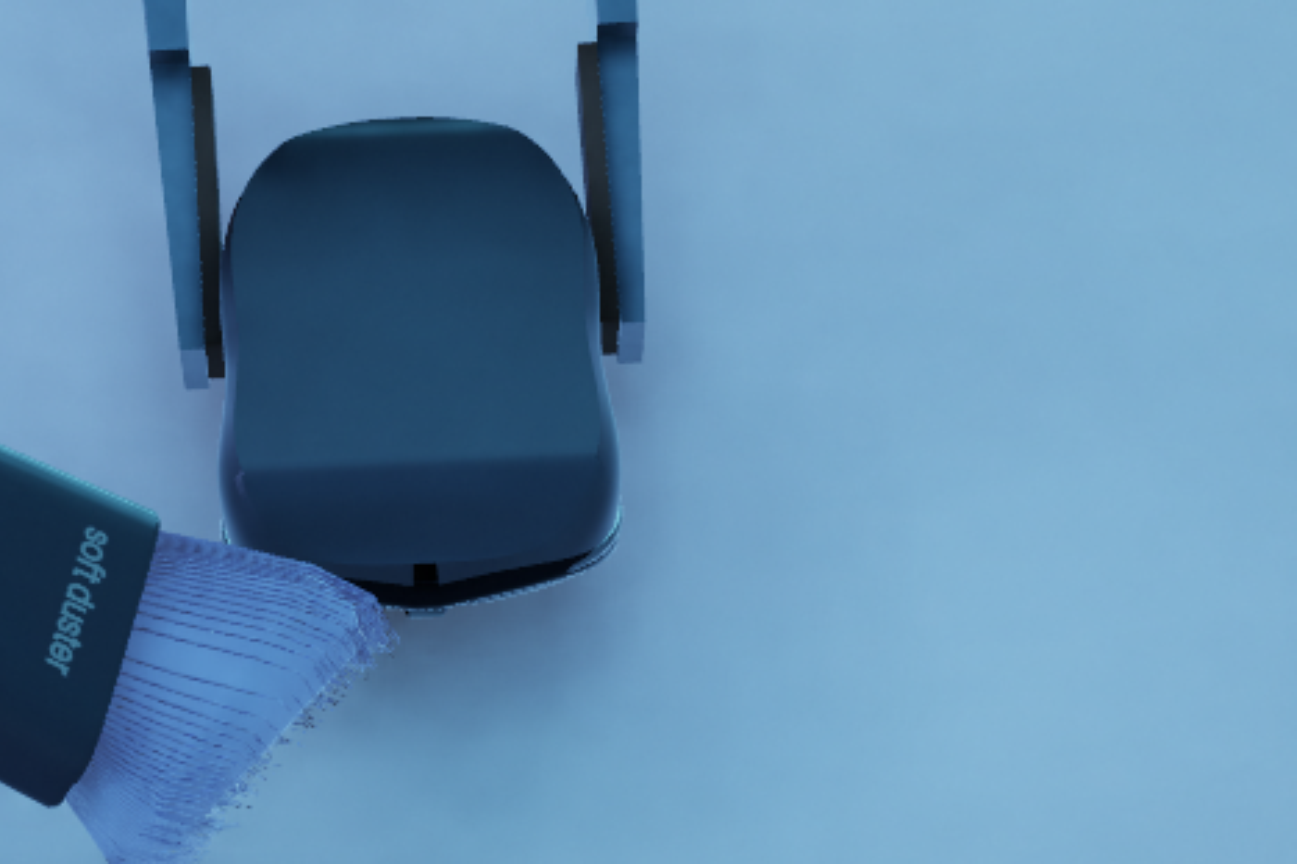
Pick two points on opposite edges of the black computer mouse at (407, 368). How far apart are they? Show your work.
Real size ~ 5.4 cm
Edge pixels: (224, 368), (601, 368)
Size in the image = 601 - 224 = 377 px
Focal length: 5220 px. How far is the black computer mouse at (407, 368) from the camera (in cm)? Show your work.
Distance from the camera = focal length * real size / size in the image = 5220 * 5.4 / 377 = 74.8 cm
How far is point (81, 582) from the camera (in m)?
0.62
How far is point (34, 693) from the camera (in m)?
0.61
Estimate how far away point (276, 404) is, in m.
0.75
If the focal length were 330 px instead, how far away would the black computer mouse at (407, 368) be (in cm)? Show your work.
Distance from the camera = focal length * real size / size in the image = 330 * 5.4 / 377 = 4.7 cm
